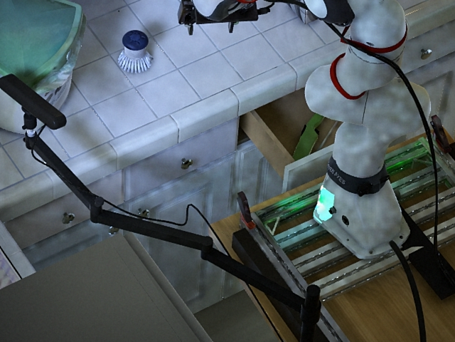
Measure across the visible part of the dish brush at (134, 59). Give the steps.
Physical size ≈ 7.5 cm
Edge pixels: (118, 59), (151, 60)
Size in the image = √((151 − 118)² + (60 − 59)²) = 33 px
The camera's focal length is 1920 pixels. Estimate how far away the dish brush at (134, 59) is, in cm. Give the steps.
Distance from the camera = focal length × physical size ÷ size in the image = 1920 × 7.5 ÷ 33 = 436.4 cm
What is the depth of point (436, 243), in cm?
402.5
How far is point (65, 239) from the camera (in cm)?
430.5
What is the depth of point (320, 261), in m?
4.073
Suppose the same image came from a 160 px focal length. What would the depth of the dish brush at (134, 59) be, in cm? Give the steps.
Distance from the camera = focal length × physical size ÷ size in the image = 160 × 7.5 ÷ 33 = 36.4 cm
